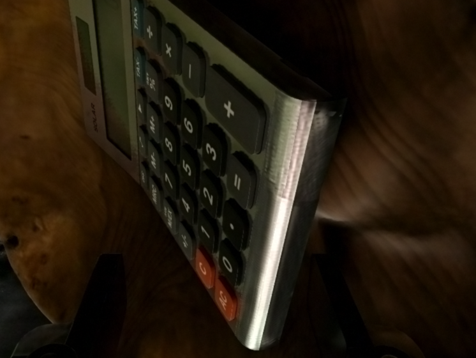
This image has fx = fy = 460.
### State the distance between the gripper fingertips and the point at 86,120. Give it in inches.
About 4.8 in

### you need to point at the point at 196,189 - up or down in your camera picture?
Up

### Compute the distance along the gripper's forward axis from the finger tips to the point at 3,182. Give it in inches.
About 4.6 in

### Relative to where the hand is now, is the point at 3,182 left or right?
Left

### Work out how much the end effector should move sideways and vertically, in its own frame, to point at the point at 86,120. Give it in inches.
Left by 2.6 in, then up by 0.6 in

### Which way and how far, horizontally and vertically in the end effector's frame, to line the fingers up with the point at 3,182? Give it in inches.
Left by 4.8 in, then down by 1.1 in

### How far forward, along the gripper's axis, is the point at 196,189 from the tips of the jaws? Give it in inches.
About 0.6 in

